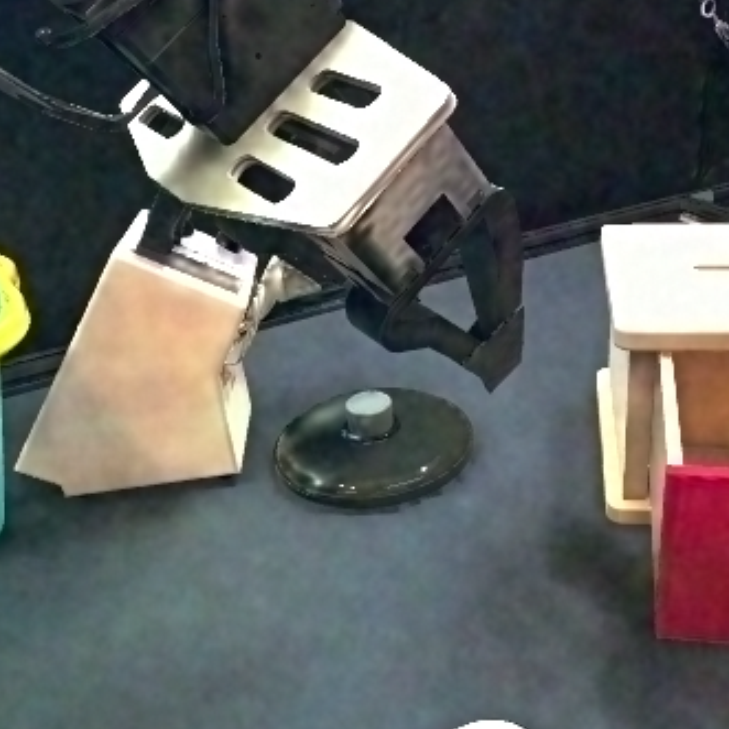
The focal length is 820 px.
Straight-line distance, the knife block at (157, 423) to the point at (494, 534): 0.18 m.
Of the point at (697, 64) and the knife block at (157, 423), the lower depth value goes to the knife block at (157, 423).
The point at (329, 406) is more remote from the camera than the point at (683, 300) by 0.13 m.
